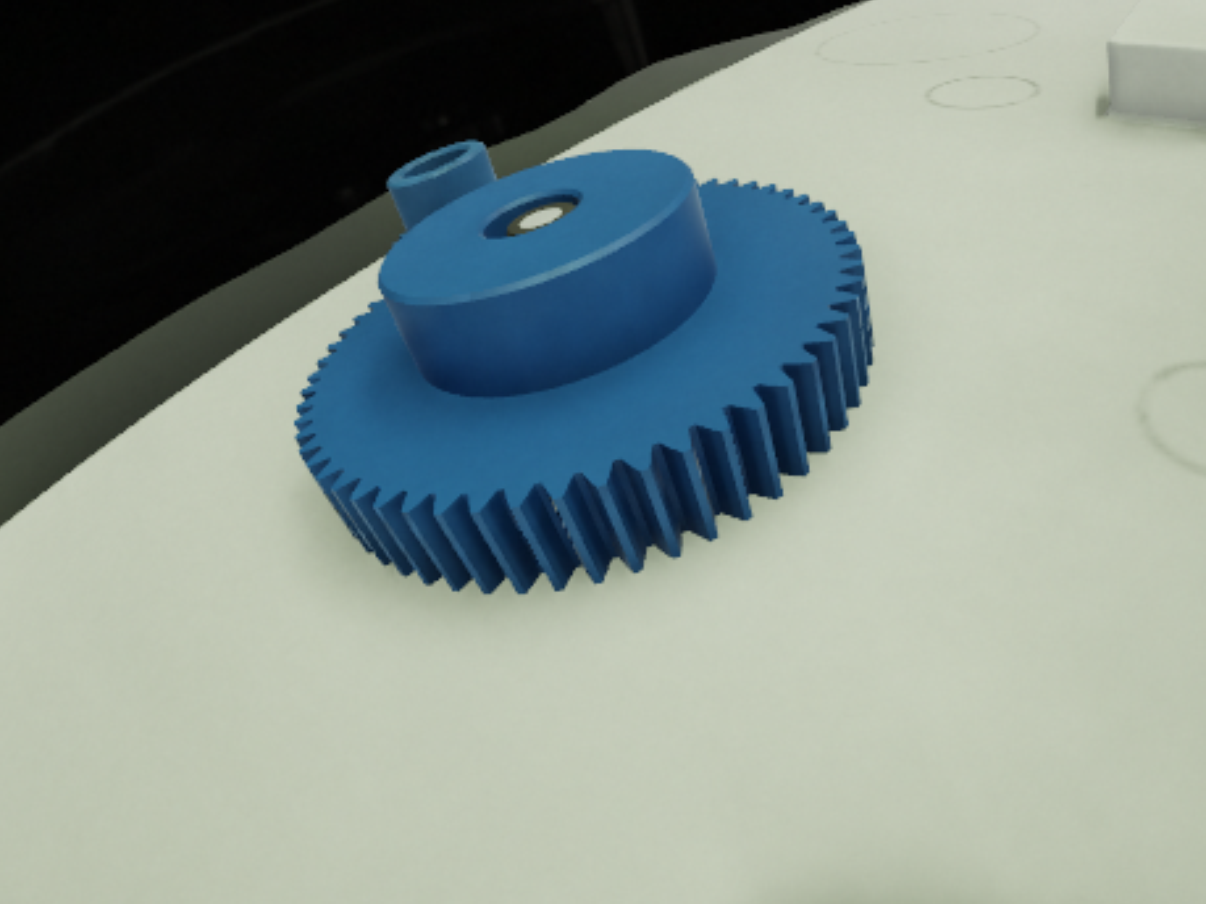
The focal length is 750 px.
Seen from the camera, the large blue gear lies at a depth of 6.4 cm.
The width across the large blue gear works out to 5.4 cm.
